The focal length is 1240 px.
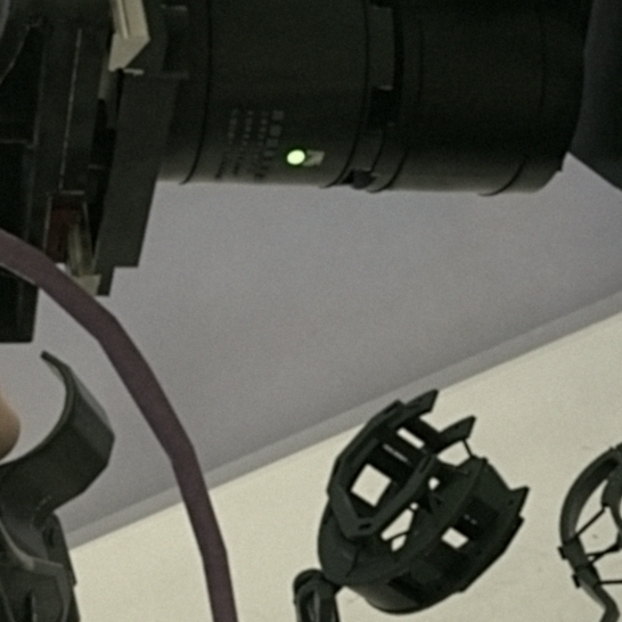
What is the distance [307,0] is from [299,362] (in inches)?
32.21

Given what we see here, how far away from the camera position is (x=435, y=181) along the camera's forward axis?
309mm

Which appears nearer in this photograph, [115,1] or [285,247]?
[115,1]

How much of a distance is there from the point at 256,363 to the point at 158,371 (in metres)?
0.093

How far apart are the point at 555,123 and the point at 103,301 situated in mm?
708

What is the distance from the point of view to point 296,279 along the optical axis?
106.8 cm

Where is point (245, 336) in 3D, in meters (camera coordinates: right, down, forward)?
(-0.055, 0.022, 1.052)

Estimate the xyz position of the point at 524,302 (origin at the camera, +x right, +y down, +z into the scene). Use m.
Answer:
(0.212, -0.008, 1.223)

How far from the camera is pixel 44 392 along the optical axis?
96.4cm

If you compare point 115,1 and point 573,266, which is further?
point 573,266

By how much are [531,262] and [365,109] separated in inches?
37.49

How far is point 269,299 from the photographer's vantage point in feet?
3.467

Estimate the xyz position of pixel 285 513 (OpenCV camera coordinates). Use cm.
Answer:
(-2.0, 15.9, 97.5)

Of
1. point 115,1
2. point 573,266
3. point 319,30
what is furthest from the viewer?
point 573,266

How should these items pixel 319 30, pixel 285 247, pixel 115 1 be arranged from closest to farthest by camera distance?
pixel 115 1 < pixel 319 30 < pixel 285 247

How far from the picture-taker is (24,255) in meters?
0.258

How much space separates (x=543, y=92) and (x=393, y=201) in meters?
0.809

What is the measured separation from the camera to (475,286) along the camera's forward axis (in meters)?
1.183

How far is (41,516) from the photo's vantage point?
0.425 m

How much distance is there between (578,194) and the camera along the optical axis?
4.031ft

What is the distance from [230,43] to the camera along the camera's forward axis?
27.2 centimetres

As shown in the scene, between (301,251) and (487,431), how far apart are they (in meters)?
0.221
